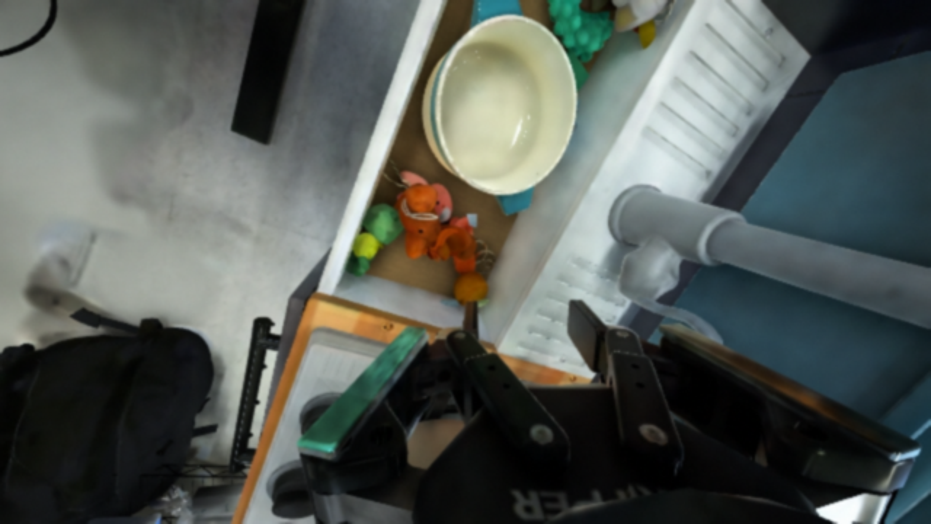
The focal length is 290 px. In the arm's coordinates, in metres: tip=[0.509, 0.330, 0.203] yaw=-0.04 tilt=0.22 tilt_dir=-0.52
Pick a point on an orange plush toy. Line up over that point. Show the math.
Orange plush toy: pixel (445, 240)
Going straight down, the gripper lands at: (472, 244)
Error right in the image ≈ -0.031 m
Error up in the image ≈ 0.016 m
Image right, in the arm's axes = (cos(yaw), sin(yaw)) = (cos(-0.04), sin(-0.04)) = (0.999, -0.040)
Image up, in the arm's axes = (-sin(yaw), cos(yaw)) = (0.040, 0.999)
Move = error right × image right + error up × image up = -0.031 × (0.999, -0.040) + 0.016 × (0.040, 0.999) = (-0.030, 0.017) m
New position = tip + move = (0.509, 0.330) + (-0.030, 0.017) = (0.479, 0.347) m
Distance to move = √((-0.030)² + 0.017²) = 0.034 m
Lined up to begin with (within 0.02 m)? 0.034 ≥ 0.02, so no
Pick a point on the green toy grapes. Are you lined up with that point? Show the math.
Green toy grapes: pixel (581, 38)
Going straight down, the gripper lands at: (472, 244)
Error right in the image ≈ 0.098 m
Error up in the image ≈ 0.174 m
Image right, in the arm's axes = (cos(yaw), sin(yaw)) = (cos(-0.04), sin(-0.04)) = (0.999, -0.040)
Image up, in the arm's axes = (-sin(yaw), cos(yaw)) = (0.040, 0.999)
Move = error right × image right + error up × image up = 0.098 × (0.999, -0.040) + 0.174 × (0.040, 0.999) = (0.105, 0.170) m
New position = tip + move = (0.509, 0.330) + (0.105, 0.170) = (0.614, 0.500) m
Distance to move = √(0.105² + 0.170²) = 0.200 m
Lined up (within 0.02 m)? 0.200 ≥ 0.02, so no
